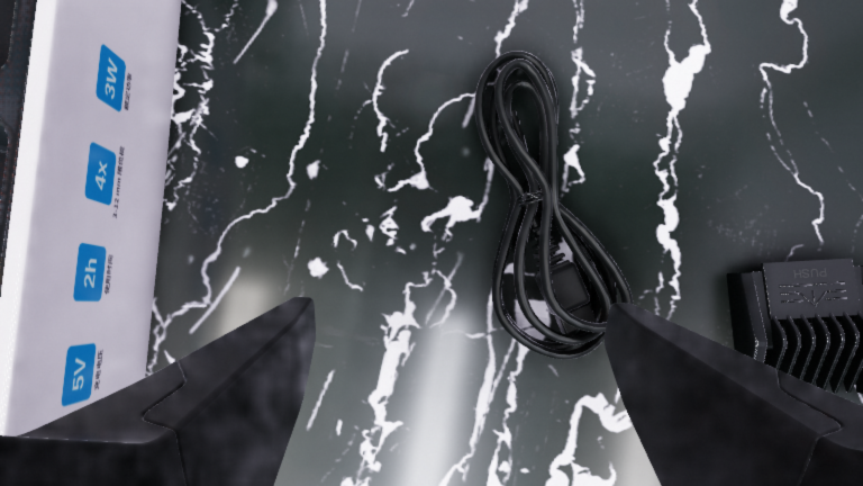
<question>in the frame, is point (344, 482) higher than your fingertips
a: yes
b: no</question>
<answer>b: no</answer>
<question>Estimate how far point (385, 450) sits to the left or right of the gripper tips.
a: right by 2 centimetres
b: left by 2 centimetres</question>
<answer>b: left by 2 centimetres</answer>
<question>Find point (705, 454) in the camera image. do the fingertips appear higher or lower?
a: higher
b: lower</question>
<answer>a: higher</answer>
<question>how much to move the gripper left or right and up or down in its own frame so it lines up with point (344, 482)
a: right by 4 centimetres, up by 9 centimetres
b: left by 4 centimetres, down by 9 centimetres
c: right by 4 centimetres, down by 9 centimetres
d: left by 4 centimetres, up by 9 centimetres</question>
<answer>b: left by 4 centimetres, down by 9 centimetres</answer>
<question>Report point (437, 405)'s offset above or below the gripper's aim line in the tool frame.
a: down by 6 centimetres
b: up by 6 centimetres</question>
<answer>a: down by 6 centimetres</answer>
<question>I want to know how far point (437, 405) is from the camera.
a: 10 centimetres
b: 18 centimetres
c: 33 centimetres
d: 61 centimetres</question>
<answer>b: 18 centimetres</answer>
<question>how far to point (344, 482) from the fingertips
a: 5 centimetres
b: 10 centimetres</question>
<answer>b: 10 centimetres</answer>
